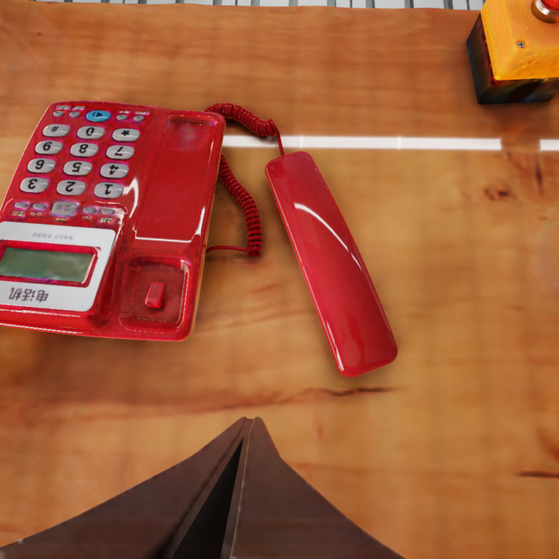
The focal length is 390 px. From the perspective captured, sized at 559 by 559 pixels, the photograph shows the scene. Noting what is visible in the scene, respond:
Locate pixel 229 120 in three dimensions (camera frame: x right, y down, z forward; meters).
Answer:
(-0.048, -0.153, 0.376)

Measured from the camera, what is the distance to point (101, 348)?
32.6 cm

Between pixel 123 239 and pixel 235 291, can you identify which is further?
pixel 235 291

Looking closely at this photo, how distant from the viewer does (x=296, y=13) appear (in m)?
0.404

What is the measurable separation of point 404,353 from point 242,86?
0.293 meters

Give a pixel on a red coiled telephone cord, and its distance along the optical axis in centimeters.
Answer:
(254, 225), 33.4 centimeters

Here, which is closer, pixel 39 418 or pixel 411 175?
pixel 39 418

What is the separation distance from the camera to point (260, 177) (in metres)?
0.360

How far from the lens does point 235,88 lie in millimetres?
384

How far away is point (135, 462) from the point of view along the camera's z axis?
0.996 ft

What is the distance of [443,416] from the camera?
12.06 inches

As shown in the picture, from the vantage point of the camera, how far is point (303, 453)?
11.89 inches

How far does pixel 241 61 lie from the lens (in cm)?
39.2

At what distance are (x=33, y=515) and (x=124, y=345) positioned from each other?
139 mm

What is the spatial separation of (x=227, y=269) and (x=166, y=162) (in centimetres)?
10.1

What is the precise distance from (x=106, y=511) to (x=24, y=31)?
1.714 ft

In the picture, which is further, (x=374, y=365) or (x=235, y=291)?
(x=235, y=291)

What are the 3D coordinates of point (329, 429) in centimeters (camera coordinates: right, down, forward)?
(3.9, 11.7, 30.6)
